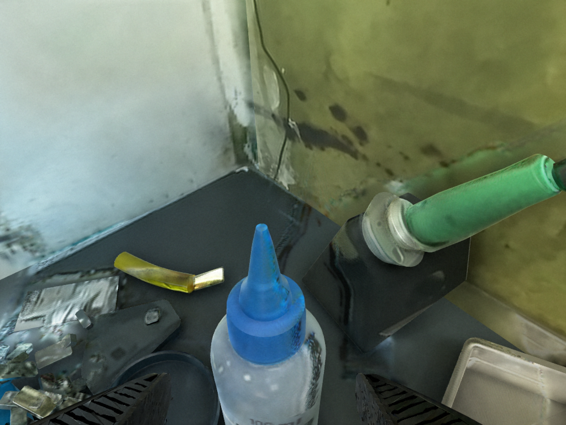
The move that takes the tool tip to the spot at pixel x=316, y=268, in its own frame, is 0.9 inches right, 0.5 inches up and 2.9 inches forward.
The move that takes the tool tip to the soldering iron stand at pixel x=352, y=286, in its own frame, is 1.5 inches right, 0.4 inches up and 1.9 inches forward.
The move that takes the tool tip to the spot at pixel x=51, y=410, in its own frame, is 3.4 inches left, 1.2 inches down and 0.8 inches forward.
Looking at the silvery rectangular sheet located at x=46, y=304 and the metal scrap located at x=22, y=368, the one closer to the robot's fingers is the metal scrap.
